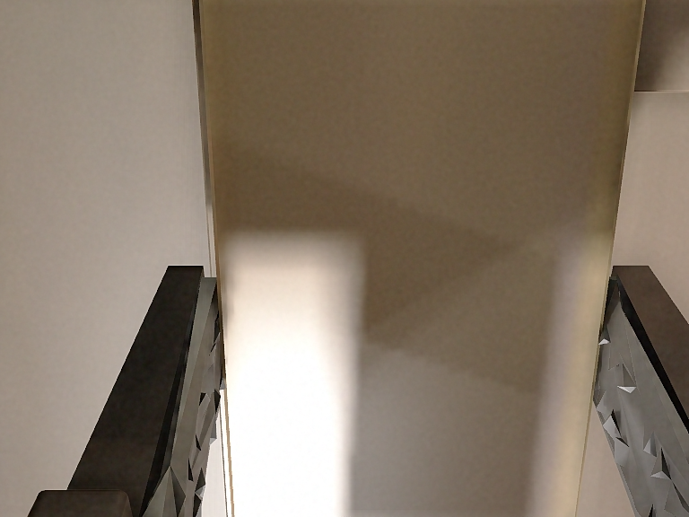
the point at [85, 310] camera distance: 5.9 in
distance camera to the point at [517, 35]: 3.3 in
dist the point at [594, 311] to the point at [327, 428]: 1.4 in
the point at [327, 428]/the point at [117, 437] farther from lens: The point at [327, 428]
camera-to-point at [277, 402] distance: 4.0 in
